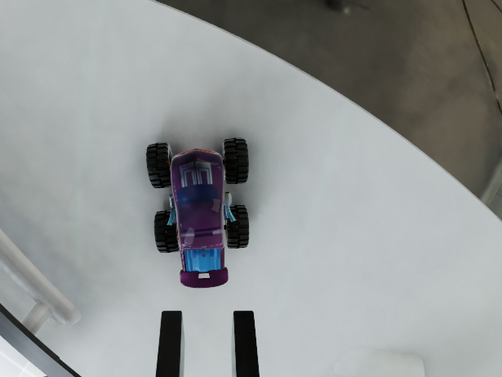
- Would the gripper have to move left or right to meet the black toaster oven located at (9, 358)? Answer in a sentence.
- I'd say left.
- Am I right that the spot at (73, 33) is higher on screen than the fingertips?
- Yes.
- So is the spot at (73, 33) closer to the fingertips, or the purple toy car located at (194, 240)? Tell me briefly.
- Looks like the purple toy car located at (194, 240).
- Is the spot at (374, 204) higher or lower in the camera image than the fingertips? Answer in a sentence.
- In the camera image, the spot at (374, 204) appears higher than the fingertips.
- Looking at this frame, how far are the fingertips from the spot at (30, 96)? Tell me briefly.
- About 166 millimetres straight-line.
